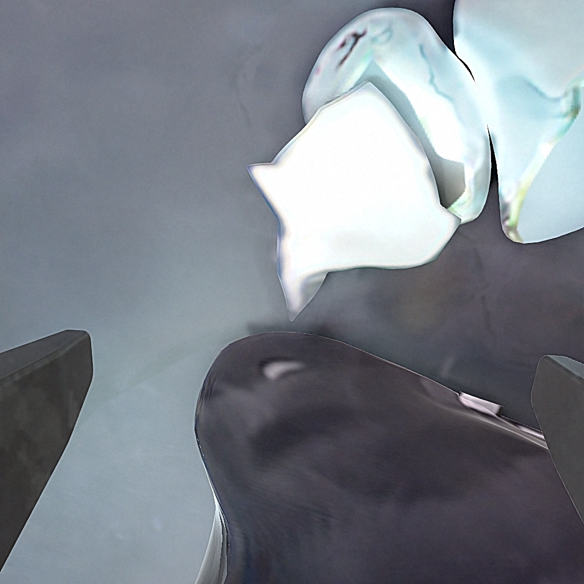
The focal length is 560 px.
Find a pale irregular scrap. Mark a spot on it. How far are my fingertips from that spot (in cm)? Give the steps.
Where the fingertips would meet: at (314, 368), depth ≈ 10.9 cm
Pale irregular scrap: at (353, 155), depth ≈ 18.1 cm
Forward = object depth - fingertip depth = 18.1 - 10.9 = 7.2 cm
Right of the fingertips ≈ 1.6 cm
Down from the fingertips ≈ -5.9 cm
Distance = sqrt(forward^2 + right^2 + down^2) = sqrt(7.2^2 + 1.6^2 + (-5.9)^2) = 9.4 cm
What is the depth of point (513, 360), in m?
0.22
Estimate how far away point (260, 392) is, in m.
0.22
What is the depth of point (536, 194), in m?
0.18
